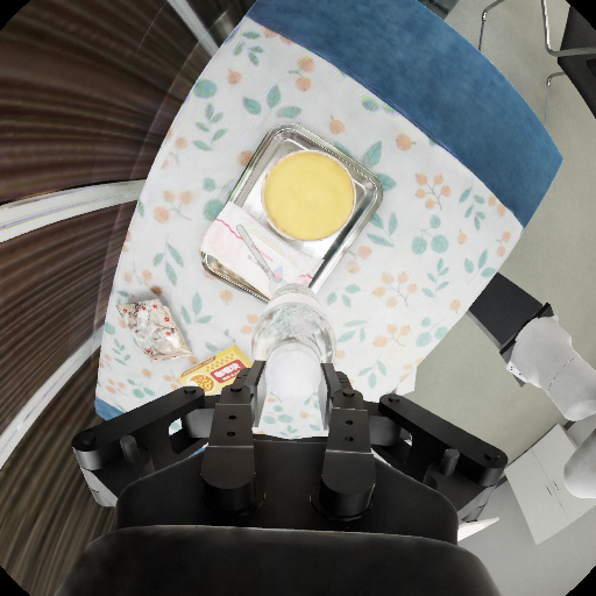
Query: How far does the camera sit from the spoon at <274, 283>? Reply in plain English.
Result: The depth is 38.3 centimeters.
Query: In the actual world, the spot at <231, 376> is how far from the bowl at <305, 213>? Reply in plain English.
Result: Straight line: 32.6 centimeters.
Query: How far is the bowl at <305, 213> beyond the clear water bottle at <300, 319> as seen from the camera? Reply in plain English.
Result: Around 16.7 centimeters, I think.
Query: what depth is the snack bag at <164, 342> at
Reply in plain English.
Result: Looks like 44.5 centimeters.
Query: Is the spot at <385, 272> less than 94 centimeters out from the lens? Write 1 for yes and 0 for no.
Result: 1
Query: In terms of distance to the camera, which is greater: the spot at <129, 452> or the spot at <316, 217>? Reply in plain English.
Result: The spot at <316, 217>.
